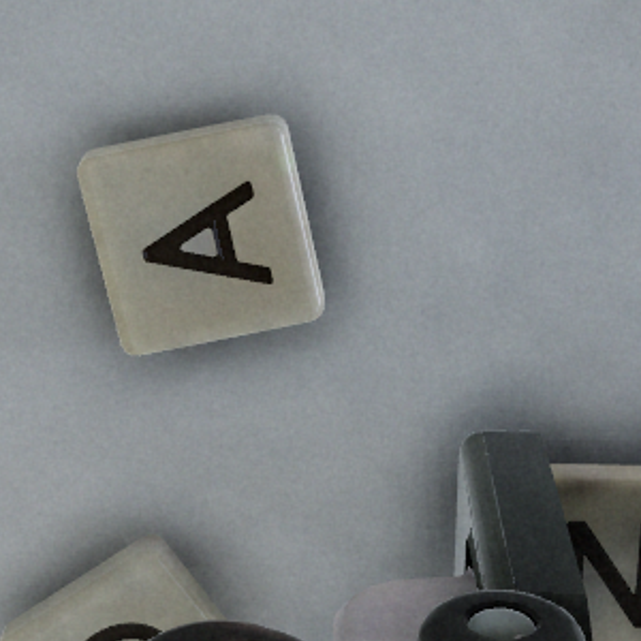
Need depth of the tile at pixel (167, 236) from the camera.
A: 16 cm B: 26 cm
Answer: A: 16 cm
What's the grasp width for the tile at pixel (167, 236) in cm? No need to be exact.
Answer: 2 cm
